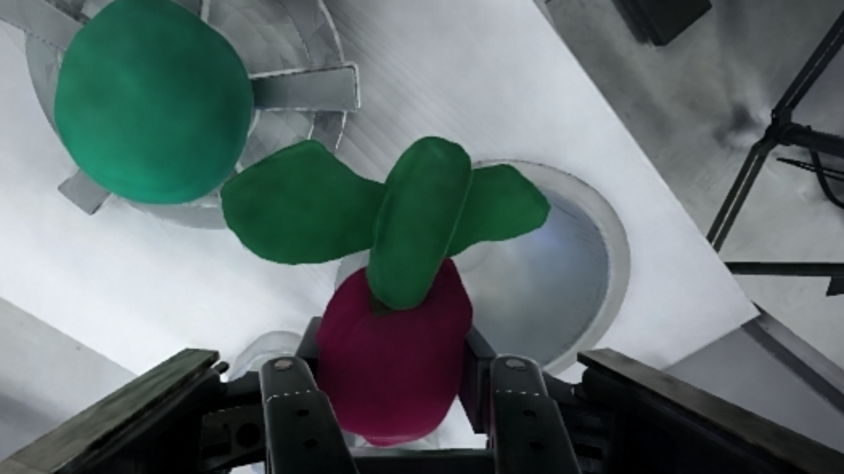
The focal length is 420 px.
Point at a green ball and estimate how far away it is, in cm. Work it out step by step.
Position in the image: (142, 111)
Edges: (89, 179), (215, 28)
Size in the image = √((215 − 89)² + (179 − 28)²) = 197 px
Real size ≈ 6.2 cm
Depth = focal length × real size / size in the image = 420 × 6.2 / 197 = 13.2 cm
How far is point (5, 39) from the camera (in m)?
0.18
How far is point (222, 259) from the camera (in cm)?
22.9
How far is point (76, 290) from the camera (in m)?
0.24
